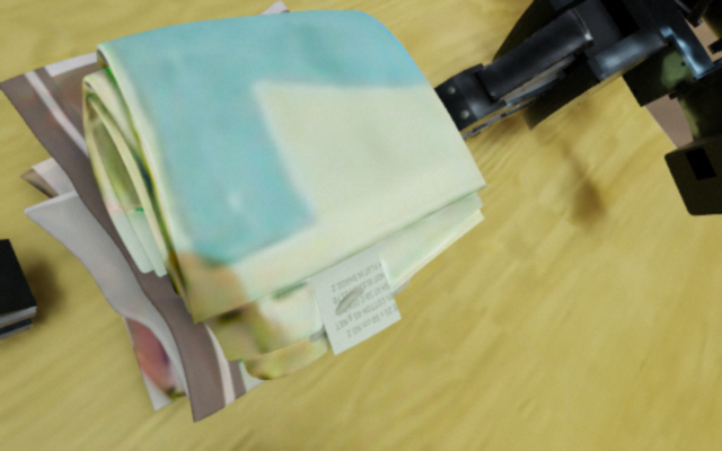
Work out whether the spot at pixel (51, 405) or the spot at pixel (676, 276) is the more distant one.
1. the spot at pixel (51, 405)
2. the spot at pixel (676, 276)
2.
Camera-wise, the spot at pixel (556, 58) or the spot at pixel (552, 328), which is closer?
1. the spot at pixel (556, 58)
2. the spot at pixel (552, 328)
1.
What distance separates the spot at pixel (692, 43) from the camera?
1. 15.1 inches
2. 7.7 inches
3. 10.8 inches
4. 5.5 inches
2.
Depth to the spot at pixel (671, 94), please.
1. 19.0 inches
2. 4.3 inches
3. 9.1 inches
3.
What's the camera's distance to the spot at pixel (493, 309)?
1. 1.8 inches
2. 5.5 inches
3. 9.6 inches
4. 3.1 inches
3.
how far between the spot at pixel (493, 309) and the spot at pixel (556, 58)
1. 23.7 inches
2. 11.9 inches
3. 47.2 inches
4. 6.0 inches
4.
